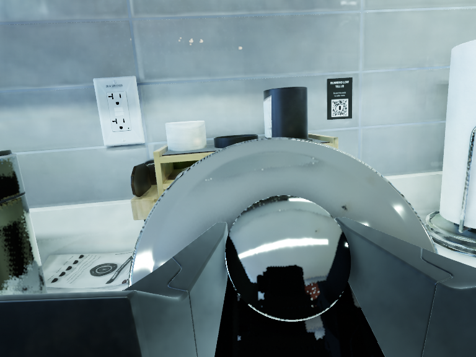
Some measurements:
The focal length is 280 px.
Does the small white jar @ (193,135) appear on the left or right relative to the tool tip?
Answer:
Left, I think.
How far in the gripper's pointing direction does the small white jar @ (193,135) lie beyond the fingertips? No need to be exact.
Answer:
Looks like 13 inches.
